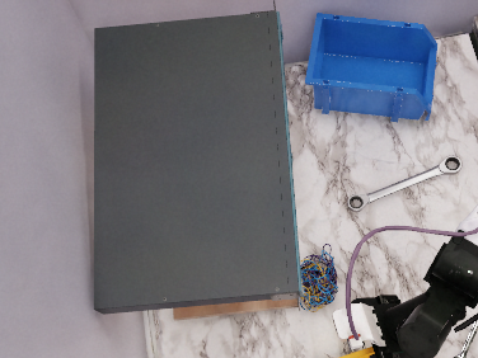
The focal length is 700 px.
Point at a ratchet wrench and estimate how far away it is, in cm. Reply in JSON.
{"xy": [439, 169], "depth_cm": 133.5}
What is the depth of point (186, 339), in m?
1.249
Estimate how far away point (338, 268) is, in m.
1.286
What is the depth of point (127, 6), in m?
1.228
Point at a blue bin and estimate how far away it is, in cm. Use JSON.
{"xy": [396, 61], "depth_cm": 143.0}
